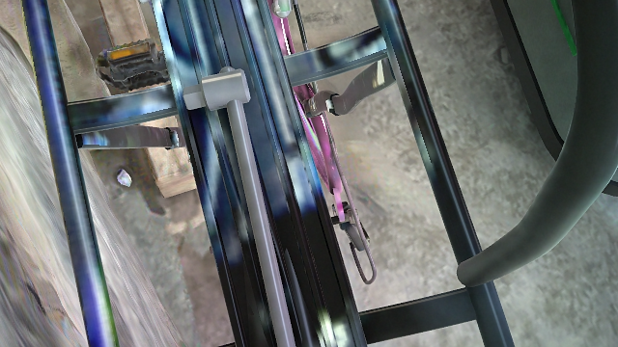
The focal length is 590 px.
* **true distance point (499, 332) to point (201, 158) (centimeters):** 12
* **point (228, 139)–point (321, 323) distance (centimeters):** 7
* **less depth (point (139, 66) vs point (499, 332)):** point (499, 332)
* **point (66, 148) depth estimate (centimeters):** 22
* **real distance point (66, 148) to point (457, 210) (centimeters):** 14
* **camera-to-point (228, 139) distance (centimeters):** 22
